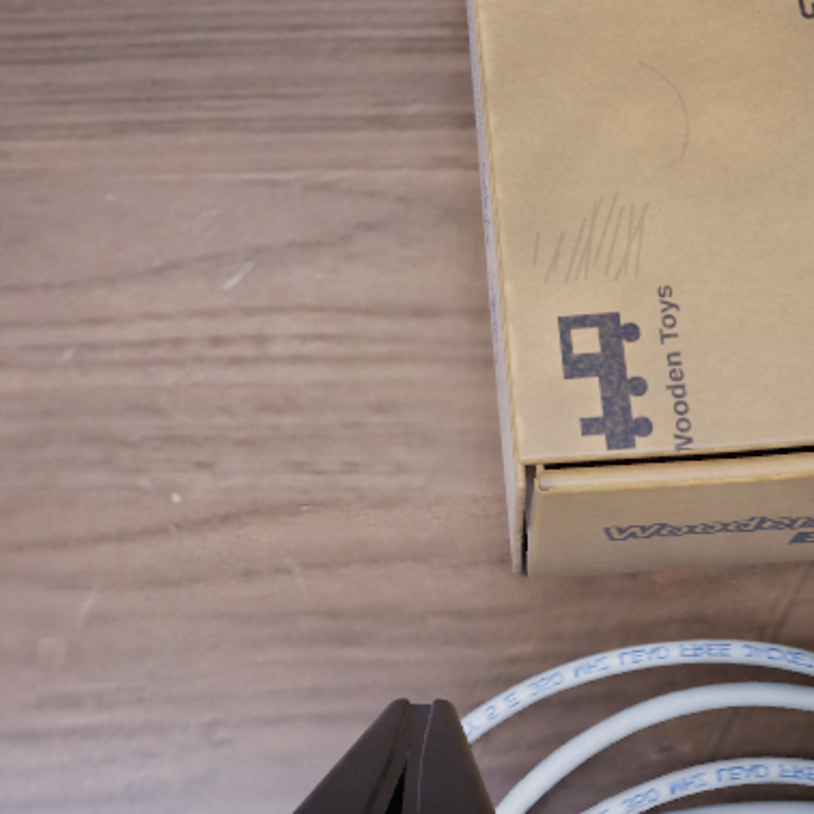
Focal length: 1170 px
From the wrist camera view, how far is the surface at (91, 795) from the fingertips?
Answer:
around 155 millimeters
